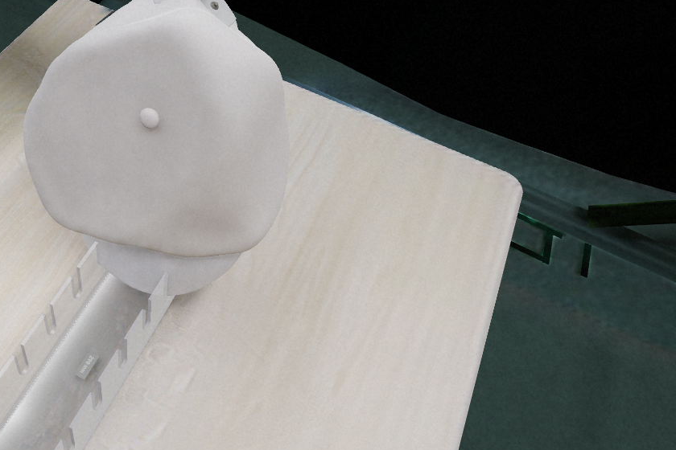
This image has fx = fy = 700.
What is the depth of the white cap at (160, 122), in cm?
50.5
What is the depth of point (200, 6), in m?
0.503
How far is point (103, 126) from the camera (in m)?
0.500
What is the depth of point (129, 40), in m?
0.461
